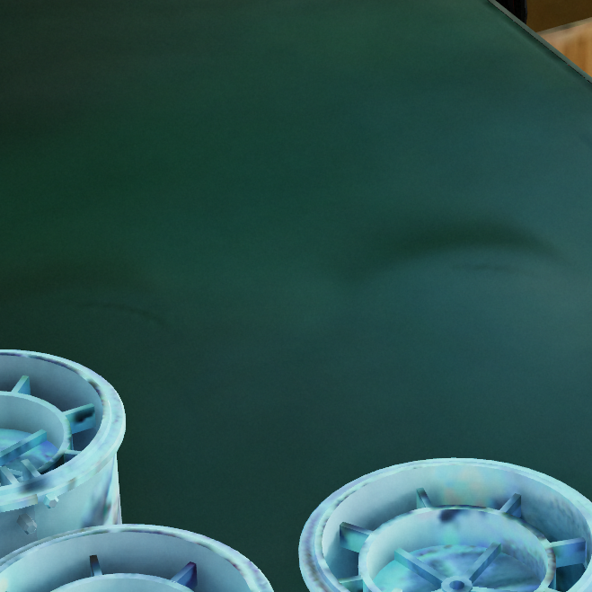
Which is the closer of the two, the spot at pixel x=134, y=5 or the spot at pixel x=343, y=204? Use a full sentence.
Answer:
Of the spot at pixel x=134, y=5 and the spot at pixel x=343, y=204, nearest the camera position is the spot at pixel x=343, y=204.
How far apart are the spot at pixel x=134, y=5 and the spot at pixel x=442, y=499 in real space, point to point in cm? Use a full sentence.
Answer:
The 3D distance between the spot at pixel x=134, y=5 and the spot at pixel x=442, y=499 comes to 35.7 cm.
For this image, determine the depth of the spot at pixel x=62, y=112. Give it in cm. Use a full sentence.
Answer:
From where the picture was taken, the spot at pixel x=62, y=112 is about 71.3 cm away.
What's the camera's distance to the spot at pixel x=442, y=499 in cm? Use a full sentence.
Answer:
Looking through the camera, the spot at pixel x=442, y=499 is about 45.5 cm away.
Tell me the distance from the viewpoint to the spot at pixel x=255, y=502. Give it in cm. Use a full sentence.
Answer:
The spot at pixel x=255, y=502 has a depth from the camera of 54.0 cm.
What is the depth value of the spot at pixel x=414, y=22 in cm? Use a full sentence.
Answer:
The spot at pixel x=414, y=22 has a depth from the camera of 76.2 cm.
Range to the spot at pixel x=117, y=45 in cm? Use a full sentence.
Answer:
The depth at the spot at pixel x=117, y=45 is 75.3 cm.
